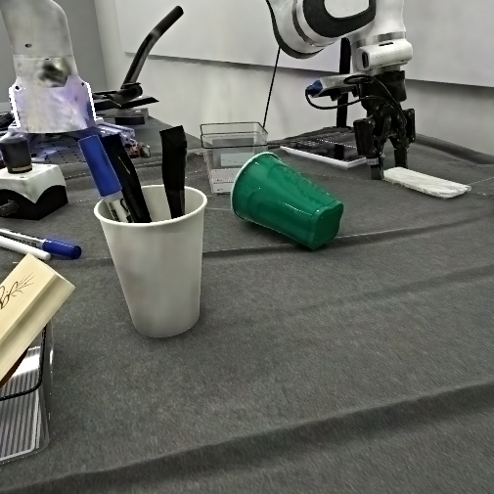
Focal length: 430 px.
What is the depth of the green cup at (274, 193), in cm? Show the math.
True size ≈ 13.9 cm
Opposite edges: (235, 178), (340, 220)
Apparent size = √((340 - 235)² + (220 - 178)²) = 113 px
Distance from the camera = focal length × true size / apparent size = 430 × 13.9 / 113 = 52.9 cm
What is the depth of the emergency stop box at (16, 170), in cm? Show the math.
True size ≈ 11.8 cm
Opposite edges: (3, 138), (37, 221)
Apparent size = √((37 - 3)² + (221 - 138)²) = 90 px
Distance from the camera = focal length × true size / apparent size = 430 × 11.8 / 90 = 56.4 cm
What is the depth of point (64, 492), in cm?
23.8
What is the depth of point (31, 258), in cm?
29.6
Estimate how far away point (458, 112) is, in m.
0.885
